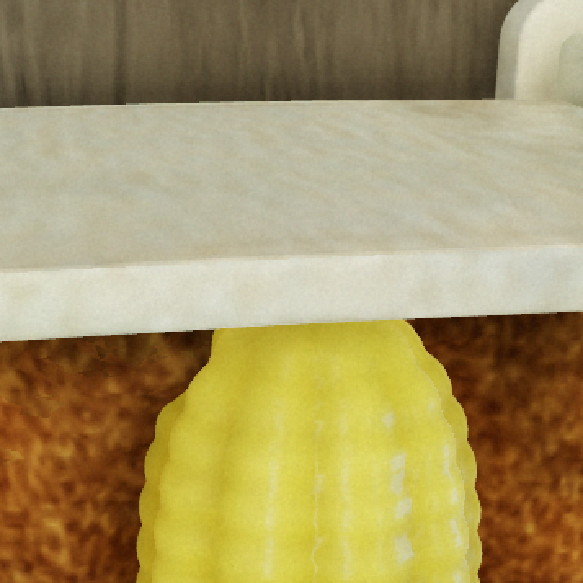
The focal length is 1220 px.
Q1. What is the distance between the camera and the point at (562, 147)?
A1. Estimated at 143 millimeters.

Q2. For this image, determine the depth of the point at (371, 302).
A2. The depth is 95 millimeters.

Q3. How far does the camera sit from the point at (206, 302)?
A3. The camera is 92 millimeters from the point at (206, 302).

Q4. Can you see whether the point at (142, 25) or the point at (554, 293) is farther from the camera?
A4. The point at (142, 25) is the farther one.

